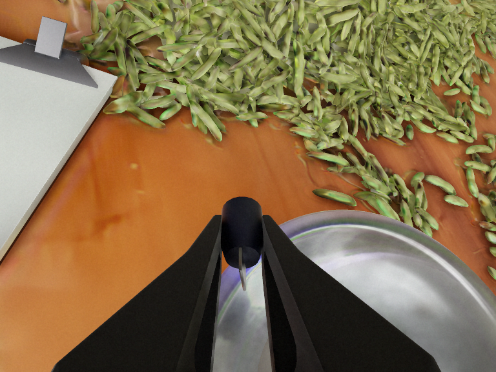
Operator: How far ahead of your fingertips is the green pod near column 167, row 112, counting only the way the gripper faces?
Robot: ~20.0cm
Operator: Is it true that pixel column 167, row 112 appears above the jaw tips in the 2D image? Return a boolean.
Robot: True
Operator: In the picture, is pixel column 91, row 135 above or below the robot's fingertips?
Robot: Above
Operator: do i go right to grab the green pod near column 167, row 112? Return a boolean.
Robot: False
